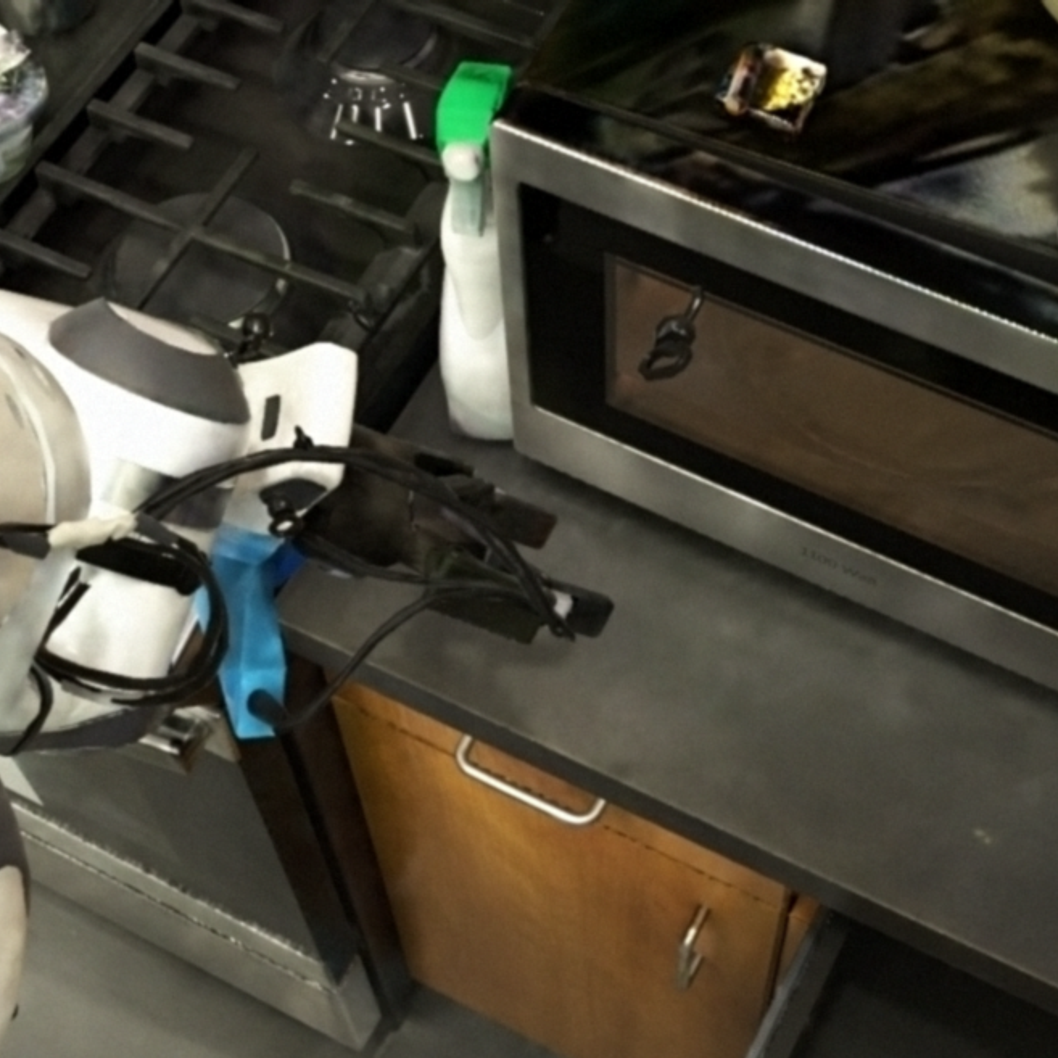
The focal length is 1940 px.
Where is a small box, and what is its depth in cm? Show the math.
Pixel: (762, 100)
Endpoints: (726, 75), (811, 107)
Apparent size = √((811 − 726)² + (107 − 75)²) = 91 px
Physical size ≈ 4.4 cm
Distance from the camera = focal length × physical size / apparent size = 1940 × 4.4 / 91 = 93.8 cm
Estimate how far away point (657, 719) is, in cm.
114.0
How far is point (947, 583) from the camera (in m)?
1.083
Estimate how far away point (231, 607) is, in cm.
92.2
